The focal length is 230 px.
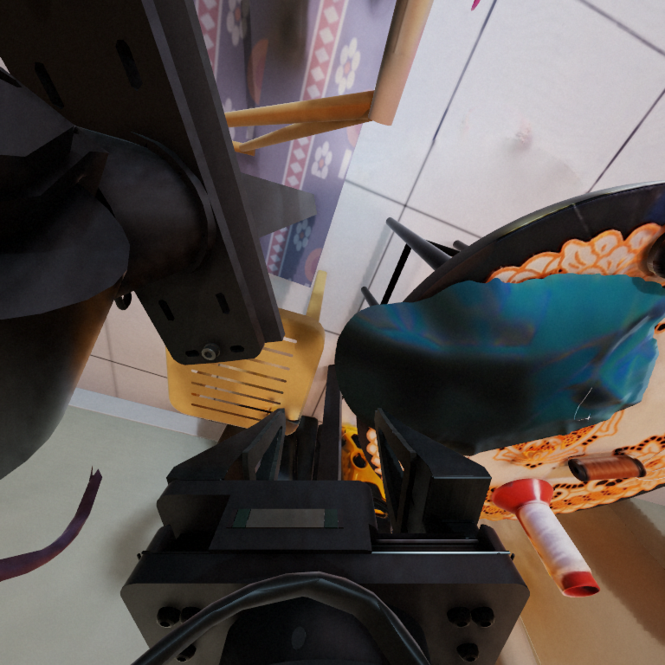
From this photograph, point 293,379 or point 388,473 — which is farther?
point 293,379

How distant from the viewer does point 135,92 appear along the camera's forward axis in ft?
0.344

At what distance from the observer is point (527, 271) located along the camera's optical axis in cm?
17.7

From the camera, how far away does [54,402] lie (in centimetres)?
5.8

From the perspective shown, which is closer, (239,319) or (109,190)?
(109,190)

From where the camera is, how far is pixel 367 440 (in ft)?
0.916

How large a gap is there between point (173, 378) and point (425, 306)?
603 millimetres

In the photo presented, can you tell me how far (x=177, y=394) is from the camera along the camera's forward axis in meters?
0.586

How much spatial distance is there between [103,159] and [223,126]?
106 mm

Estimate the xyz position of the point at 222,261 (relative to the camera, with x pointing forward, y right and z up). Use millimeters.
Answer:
(140, -65, 42)

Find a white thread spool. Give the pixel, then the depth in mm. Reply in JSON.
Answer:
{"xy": [558, 548], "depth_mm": 252}

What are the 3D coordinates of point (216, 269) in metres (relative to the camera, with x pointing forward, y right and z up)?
(0.142, -0.070, 0.038)

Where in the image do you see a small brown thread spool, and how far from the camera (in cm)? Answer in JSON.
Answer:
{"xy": [623, 463], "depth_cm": 25.6}

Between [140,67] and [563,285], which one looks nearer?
[140,67]

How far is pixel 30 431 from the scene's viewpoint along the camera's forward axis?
5.7cm

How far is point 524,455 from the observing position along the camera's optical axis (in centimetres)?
27.9

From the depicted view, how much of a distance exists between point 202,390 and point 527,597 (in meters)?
0.641

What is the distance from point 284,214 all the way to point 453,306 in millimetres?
277

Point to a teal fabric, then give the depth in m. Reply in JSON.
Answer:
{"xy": [542, 339], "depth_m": 0.195}

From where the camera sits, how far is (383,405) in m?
0.240

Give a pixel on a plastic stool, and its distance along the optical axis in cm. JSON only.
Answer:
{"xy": [185, 397], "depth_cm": 58.9}
